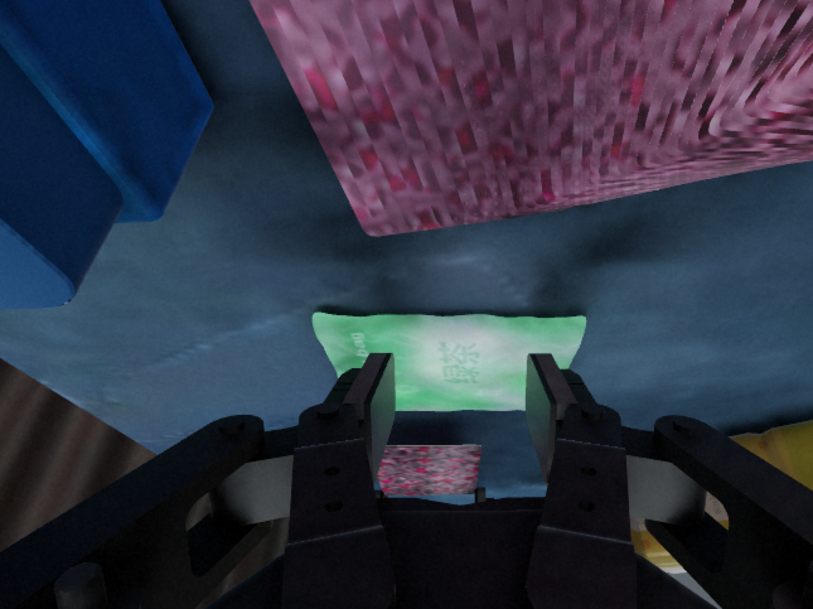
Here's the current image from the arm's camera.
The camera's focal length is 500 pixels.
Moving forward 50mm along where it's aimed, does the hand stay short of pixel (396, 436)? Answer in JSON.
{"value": true}
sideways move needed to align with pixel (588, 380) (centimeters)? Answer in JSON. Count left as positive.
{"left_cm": -5.6}
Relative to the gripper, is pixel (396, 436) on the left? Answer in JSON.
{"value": true}
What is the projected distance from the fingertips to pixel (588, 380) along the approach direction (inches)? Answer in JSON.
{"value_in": 2.5}
